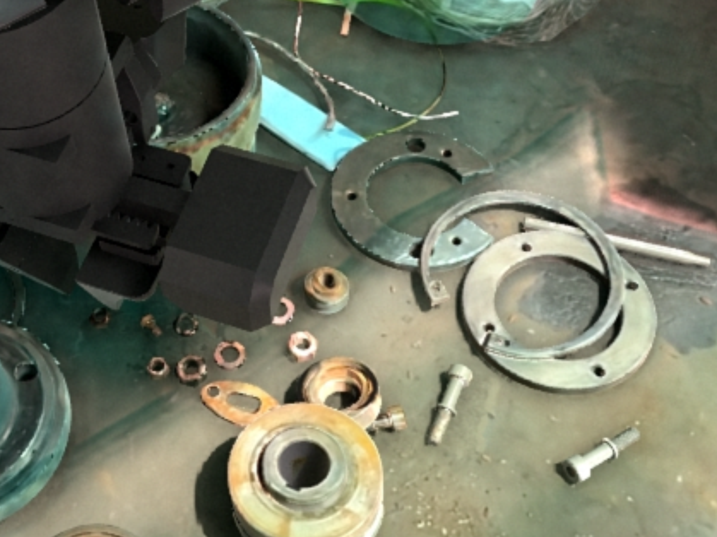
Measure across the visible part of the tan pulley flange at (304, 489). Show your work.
Real size ≈ 5.7 cm
Edges: (229, 489), (383, 489)
Size in the image = 383 - 229 = 154 px
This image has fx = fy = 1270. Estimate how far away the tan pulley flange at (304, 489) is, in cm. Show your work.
Distance = focal length * real size / size in the image = 1270 * 5.7 / 154 = 47.0 cm
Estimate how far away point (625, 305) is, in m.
0.55
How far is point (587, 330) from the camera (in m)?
0.54
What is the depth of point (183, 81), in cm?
59.7
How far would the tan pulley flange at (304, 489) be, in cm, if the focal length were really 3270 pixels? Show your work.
Distance = focal length * real size / size in the image = 3270 * 5.7 / 154 = 121.0 cm
